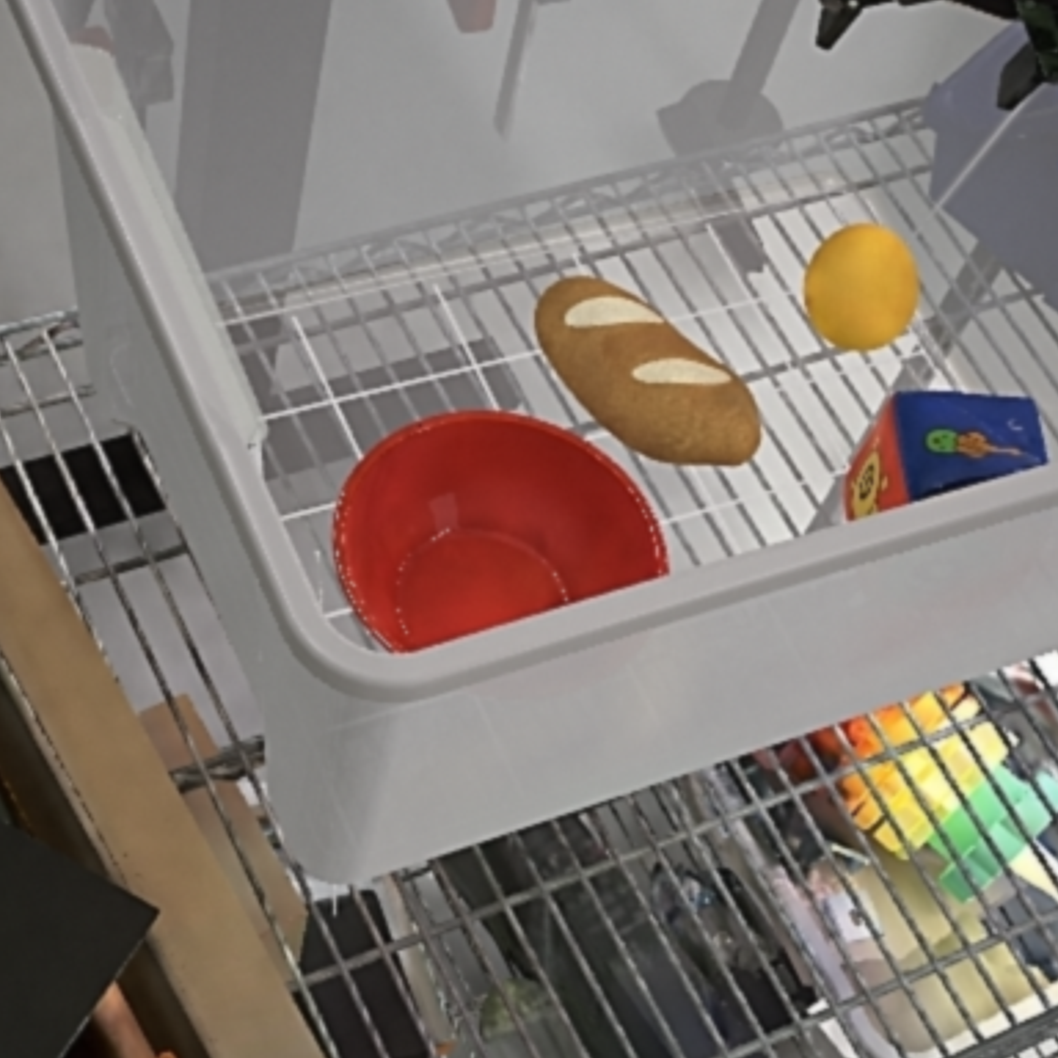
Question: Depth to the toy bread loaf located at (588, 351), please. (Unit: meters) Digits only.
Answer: 1.028

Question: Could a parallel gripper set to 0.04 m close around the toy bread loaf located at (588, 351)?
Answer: No.

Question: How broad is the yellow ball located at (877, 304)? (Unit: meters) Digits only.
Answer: 0.062

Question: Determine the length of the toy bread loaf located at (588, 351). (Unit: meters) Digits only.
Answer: 0.137

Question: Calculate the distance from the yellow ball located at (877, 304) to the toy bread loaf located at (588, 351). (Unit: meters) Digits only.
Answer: 0.164

